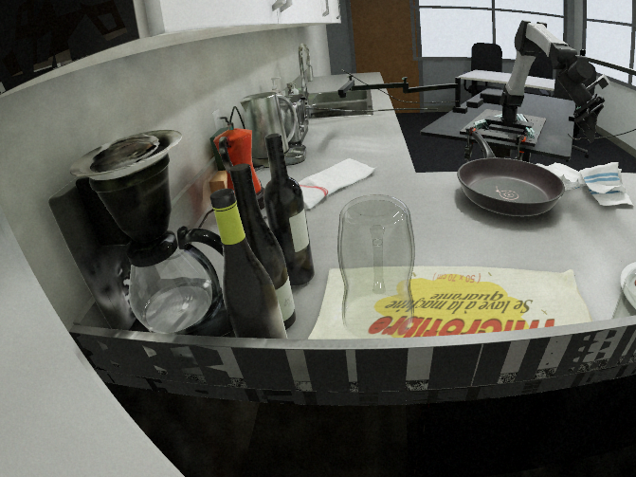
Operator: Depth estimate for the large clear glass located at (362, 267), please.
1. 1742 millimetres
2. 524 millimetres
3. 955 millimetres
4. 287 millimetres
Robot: 2
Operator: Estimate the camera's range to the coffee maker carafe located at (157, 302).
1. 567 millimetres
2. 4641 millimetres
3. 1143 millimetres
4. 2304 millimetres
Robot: 1
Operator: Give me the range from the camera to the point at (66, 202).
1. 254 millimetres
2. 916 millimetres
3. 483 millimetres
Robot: 3
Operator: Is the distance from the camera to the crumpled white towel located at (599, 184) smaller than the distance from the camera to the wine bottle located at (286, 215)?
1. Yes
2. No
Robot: 2
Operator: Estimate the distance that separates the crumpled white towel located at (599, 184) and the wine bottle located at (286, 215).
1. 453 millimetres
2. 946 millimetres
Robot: 2
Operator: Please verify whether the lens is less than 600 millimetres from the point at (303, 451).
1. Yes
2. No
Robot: 2
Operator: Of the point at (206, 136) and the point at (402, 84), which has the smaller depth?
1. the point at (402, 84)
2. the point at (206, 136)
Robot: 2
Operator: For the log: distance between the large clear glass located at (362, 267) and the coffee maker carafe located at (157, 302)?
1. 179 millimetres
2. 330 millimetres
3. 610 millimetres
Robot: 2
